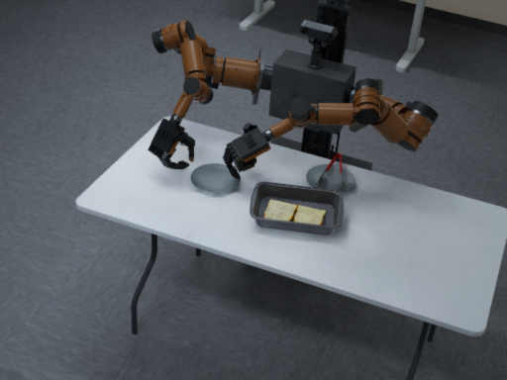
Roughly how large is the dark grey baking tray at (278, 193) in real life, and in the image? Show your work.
Physical size ≈ 35.9 cm
Opposite edges: (250, 202), (343, 214)
Apparent size = √((343 - 250)² + (214 - 202)²) = 94 px
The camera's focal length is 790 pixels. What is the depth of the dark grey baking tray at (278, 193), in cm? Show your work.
Distance from the camera = focal length × physical size / apparent size = 790 × 35.9 / 94 = 301.7 cm
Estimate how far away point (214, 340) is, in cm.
354.8
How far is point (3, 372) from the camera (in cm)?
333.1
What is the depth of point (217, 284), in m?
3.840
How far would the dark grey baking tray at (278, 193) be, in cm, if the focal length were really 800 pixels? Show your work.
Distance from the camera = focal length × physical size / apparent size = 800 × 35.9 / 94 = 305.5 cm
